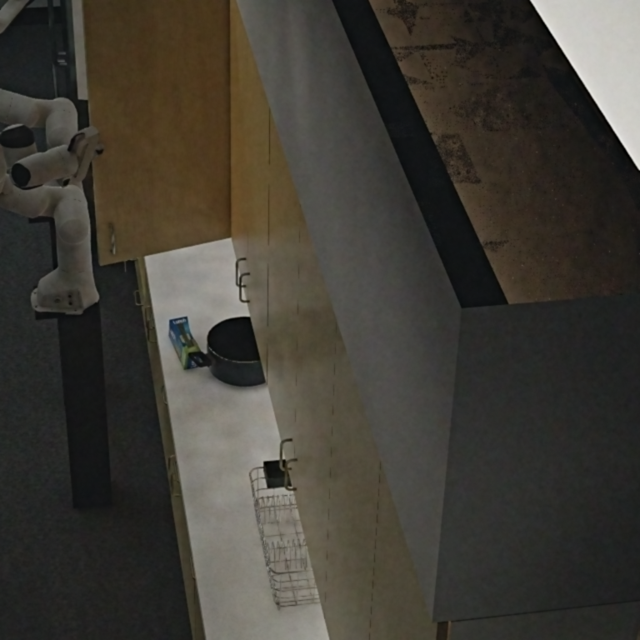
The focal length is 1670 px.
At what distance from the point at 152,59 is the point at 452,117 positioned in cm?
133.4

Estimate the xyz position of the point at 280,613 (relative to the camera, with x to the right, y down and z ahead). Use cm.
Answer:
(-10.5, 78.2, 443.5)

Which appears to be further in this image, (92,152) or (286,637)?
(92,152)

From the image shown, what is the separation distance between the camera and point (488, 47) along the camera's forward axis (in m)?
3.45

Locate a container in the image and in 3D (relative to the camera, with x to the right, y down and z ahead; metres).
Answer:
[275, 476], at (-0.124, 0.435, 4.638)

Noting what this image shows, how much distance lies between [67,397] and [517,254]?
269.8 centimetres

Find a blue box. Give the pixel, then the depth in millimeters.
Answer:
(179, 336), 5321 millimeters

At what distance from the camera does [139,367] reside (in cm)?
669.5

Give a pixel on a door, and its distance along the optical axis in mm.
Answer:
[310,448], 3974 mm

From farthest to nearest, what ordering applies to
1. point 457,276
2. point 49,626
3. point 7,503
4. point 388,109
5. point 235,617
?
point 7,503, point 49,626, point 235,617, point 388,109, point 457,276

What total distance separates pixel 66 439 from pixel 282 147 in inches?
105.14

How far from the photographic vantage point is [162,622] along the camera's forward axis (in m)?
5.57

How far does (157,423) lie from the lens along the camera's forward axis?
640.9 cm

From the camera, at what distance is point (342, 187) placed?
10.525 feet

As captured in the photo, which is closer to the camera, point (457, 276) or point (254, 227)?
point (457, 276)

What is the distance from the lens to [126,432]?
6360 mm

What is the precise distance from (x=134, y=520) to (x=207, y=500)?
1.24 meters

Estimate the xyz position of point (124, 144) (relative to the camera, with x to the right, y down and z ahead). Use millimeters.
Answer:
(-581, -522, 4955)

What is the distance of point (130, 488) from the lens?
6.10 m

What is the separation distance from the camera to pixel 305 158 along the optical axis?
362.5cm
